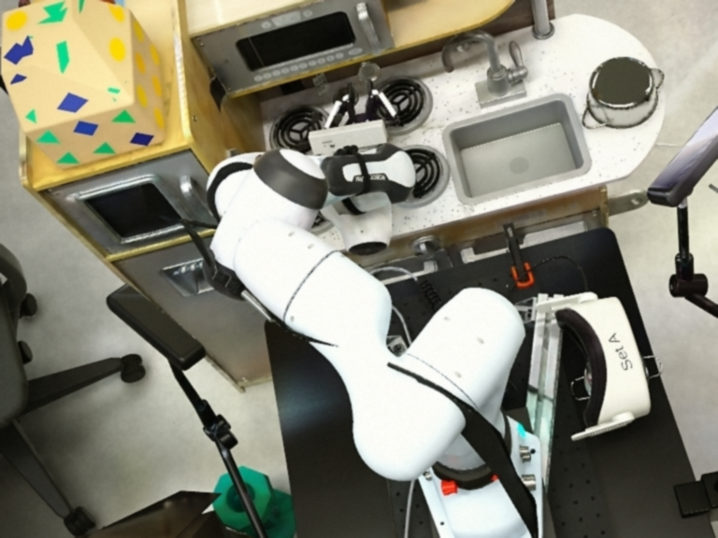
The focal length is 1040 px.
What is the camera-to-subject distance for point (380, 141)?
179.5cm

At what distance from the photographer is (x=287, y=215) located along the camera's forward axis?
1326 millimetres

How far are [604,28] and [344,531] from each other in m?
1.094

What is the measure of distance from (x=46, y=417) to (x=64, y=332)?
0.228 metres

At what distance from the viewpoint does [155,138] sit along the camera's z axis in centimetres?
158.4

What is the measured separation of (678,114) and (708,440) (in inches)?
32.21

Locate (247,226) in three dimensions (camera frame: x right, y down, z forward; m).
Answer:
(-0.142, -0.054, 1.332)

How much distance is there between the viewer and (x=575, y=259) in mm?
1686

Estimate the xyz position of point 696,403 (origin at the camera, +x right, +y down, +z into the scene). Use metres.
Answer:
(0.725, 0.289, 2.246)

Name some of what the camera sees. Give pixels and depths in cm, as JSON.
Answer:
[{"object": "silver pot", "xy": [621, 98], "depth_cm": 188.1}, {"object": "white vr headset", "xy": [593, 326], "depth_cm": 146.3}, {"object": "sink basin", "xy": [517, 139], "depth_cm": 204.6}, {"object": "microwave door", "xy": [274, 42], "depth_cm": 177.3}, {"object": "chair", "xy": [20, 390], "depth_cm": 209.1}]

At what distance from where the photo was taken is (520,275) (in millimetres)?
1673

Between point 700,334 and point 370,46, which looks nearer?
point 370,46

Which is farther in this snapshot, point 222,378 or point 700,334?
point 222,378

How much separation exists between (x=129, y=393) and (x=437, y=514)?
50.35 inches

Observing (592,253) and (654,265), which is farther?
(654,265)

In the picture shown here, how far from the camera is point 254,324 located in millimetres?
2196

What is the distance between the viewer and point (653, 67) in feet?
6.447

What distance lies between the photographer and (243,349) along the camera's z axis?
2300mm
